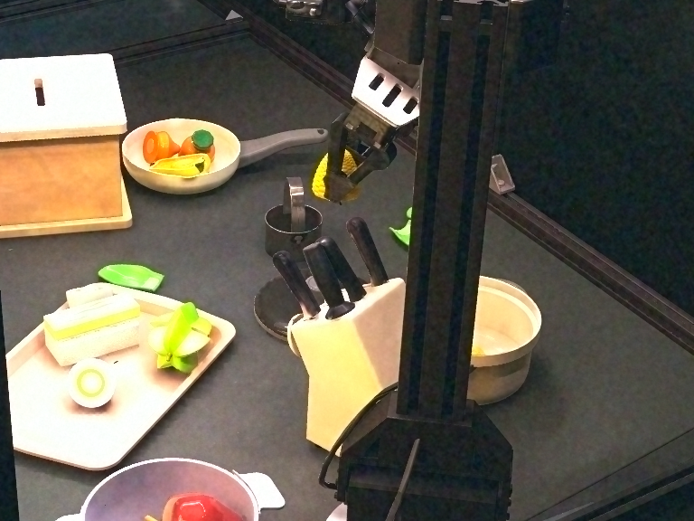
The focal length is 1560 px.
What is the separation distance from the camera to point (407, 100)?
3.842 ft

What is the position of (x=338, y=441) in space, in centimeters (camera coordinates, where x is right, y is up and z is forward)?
(-0.5, -10.8, 93.1)

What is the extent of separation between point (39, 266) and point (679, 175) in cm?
57.1

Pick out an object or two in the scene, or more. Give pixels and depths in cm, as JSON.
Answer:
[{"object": "white egg", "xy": [94, 387], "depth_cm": 122.8}, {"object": "frying pan", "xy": [230, 158], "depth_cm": 157.2}, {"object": "black-handled utensil", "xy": [314, 253], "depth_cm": 112.7}]

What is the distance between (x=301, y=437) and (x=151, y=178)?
385mm

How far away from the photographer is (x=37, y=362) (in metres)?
1.285

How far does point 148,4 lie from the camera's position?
1910 mm

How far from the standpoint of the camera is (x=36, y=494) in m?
1.154

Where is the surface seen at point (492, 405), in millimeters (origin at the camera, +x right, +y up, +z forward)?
(118, -118, 1268)

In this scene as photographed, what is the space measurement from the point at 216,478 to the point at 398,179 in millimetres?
540

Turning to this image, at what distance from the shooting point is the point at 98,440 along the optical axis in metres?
1.204

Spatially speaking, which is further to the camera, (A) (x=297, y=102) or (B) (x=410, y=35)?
(A) (x=297, y=102)

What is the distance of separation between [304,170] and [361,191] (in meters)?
0.068

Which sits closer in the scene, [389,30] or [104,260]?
[389,30]

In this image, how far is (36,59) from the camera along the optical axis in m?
1.513

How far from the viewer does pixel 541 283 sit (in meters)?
1.423

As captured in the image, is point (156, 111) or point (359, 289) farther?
point (156, 111)

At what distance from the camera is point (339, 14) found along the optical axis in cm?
117.1
